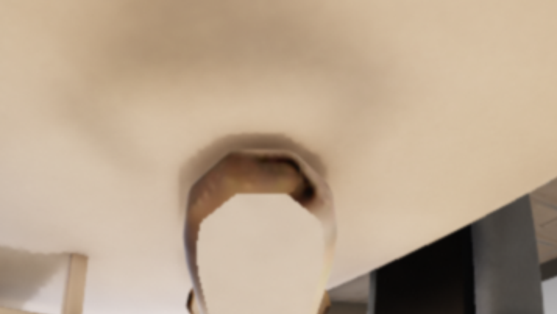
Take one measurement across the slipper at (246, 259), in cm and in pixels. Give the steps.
Actual size ≈ 8.6 cm
Endpoints: (185, 259), (333, 259)
Size in pixels = 333 - 185 = 148 px
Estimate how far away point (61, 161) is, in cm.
23.1
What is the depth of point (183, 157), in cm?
23.0
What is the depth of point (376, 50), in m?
0.158
